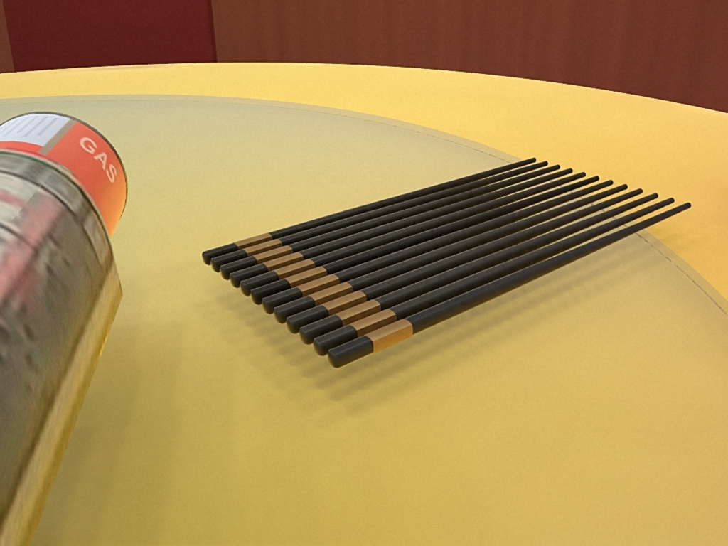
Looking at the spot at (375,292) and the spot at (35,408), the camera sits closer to the spot at (35,408).
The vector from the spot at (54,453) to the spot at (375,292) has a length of 16.4 cm.
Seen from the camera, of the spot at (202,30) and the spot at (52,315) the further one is the spot at (202,30).
